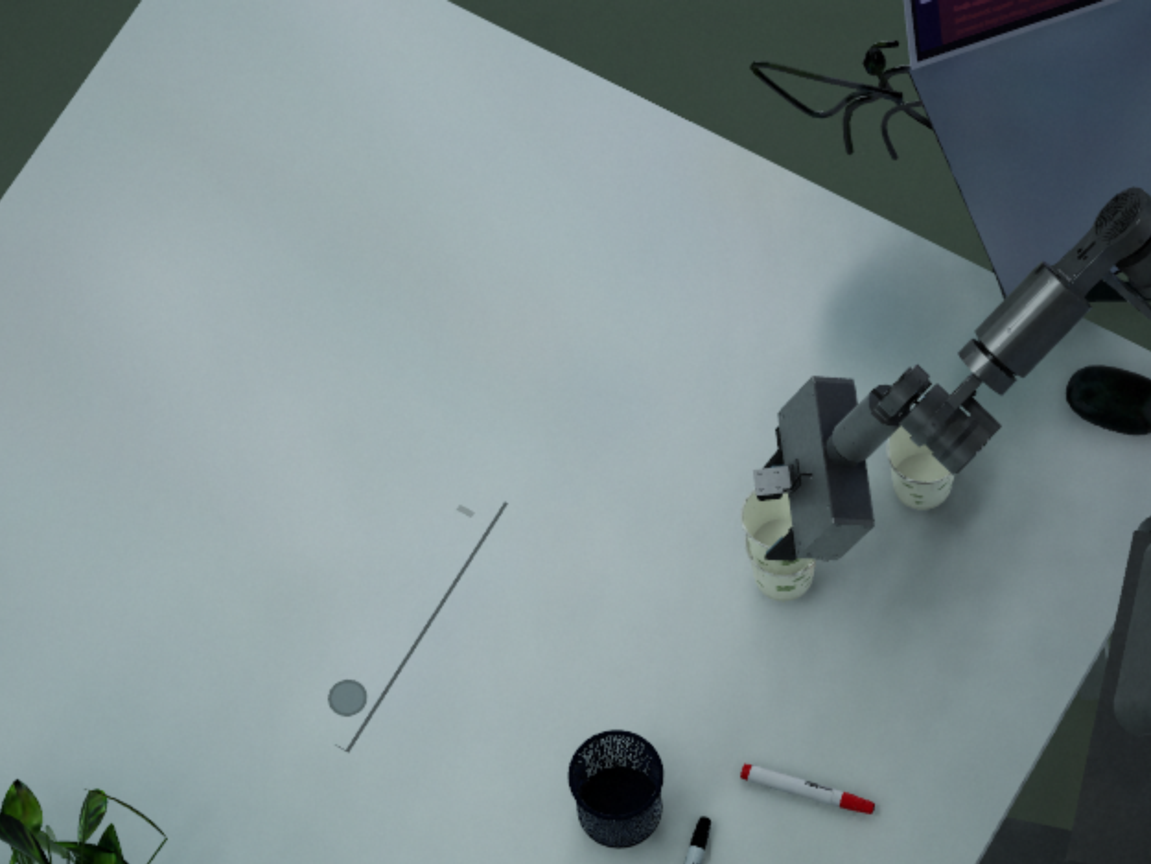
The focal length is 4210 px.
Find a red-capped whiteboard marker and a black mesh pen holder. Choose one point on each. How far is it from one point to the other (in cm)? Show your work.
Red-capped whiteboard marker: pixel (822, 796), depth ≈ 409.0 cm
Black mesh pen holder: pixel (628, 794), depth ≈ 411.2 cm
Gap across the image ≈ 18.8 cm
Depth gap = 411.2 − 409.0 = 2.2 cm
Straight-line distance = √(gap across the image² + depth gap²) = √(18.8² + 2.2²) = 18.9 cm
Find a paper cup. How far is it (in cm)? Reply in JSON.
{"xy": [783, 584], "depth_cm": 413.5}
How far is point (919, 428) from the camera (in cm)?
380.3
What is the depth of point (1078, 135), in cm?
423.8
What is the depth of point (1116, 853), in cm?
322.3
